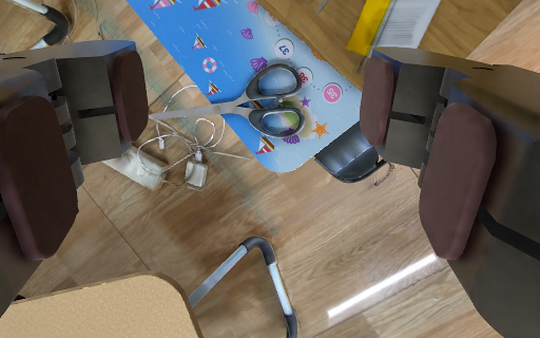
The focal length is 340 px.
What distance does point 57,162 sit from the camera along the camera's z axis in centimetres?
7.1

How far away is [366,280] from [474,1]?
0.550m

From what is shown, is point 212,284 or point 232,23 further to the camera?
point 212,284

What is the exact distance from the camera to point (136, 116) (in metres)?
0.124

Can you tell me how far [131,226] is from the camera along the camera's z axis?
793mm

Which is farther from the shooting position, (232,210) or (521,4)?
(232,210)

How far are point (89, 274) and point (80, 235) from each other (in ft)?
0.344

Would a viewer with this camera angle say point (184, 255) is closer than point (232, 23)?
No

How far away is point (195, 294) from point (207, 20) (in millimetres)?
430

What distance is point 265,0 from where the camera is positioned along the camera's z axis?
13.23 inches

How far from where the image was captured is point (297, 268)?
0.726 m

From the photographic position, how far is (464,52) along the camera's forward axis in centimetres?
30.9

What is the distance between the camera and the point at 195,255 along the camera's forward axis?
0.773m

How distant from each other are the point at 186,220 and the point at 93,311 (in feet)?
0.889

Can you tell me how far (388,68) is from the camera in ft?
0.364

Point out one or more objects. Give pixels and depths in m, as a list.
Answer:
- white charger (198, 174): 0.702 m
- white charging cable (198, 154): 0.701 m
- black handled scissors (219, 108): 0.375 m

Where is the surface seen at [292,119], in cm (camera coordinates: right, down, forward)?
(2.5, -5.3, 36.8)

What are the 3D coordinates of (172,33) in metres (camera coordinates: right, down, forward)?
(-0.108, -0.150, 0.375)
